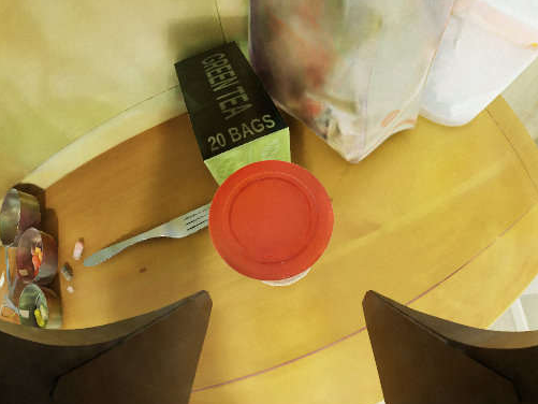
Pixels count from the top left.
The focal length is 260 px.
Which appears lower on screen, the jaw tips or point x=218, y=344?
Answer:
point x=218, y=344
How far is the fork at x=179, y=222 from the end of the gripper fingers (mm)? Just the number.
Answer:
168
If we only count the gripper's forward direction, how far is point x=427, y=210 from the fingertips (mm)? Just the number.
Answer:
129
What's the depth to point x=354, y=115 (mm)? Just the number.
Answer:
196
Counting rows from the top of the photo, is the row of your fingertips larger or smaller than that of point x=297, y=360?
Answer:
smaller
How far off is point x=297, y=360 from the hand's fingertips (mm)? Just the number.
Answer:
127
